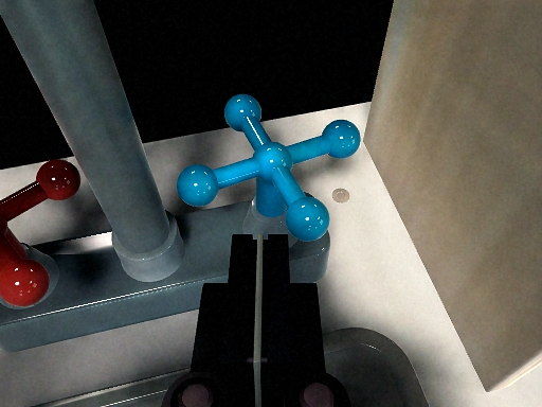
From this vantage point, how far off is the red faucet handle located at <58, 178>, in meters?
0.15 m.
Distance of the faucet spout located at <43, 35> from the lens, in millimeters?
I'd say 94 mm.
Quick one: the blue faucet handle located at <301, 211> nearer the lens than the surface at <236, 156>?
Yes.
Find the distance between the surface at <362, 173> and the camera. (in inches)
Its depth is about 9 in.
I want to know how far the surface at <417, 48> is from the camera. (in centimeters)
Estimated at 17 cm.
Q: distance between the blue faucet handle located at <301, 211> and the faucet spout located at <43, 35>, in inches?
I'd say 3 in.
